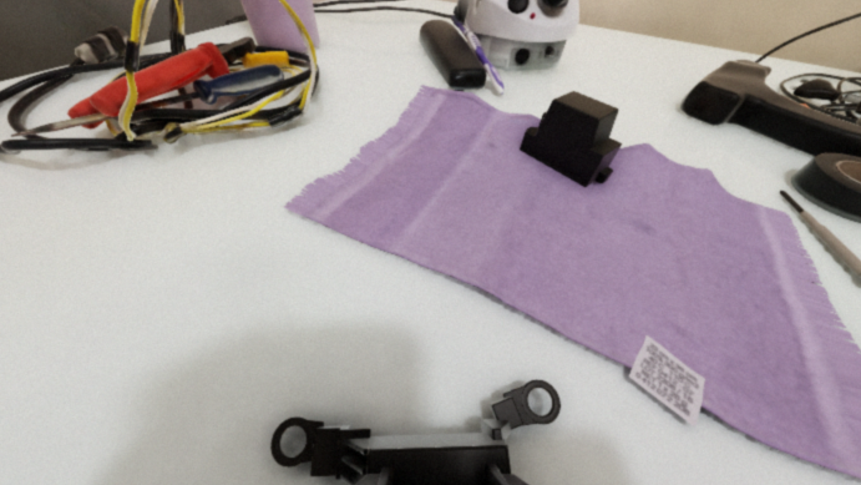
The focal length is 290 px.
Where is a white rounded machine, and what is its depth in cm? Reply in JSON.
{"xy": [506, 23], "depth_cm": 32.8}
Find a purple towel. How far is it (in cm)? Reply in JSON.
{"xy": [668, 258], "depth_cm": 18.0}
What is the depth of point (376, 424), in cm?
12.1
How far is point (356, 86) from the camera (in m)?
0.33
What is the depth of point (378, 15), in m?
0.53
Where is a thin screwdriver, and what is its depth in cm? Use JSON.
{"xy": [854, 266], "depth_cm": 17.8}
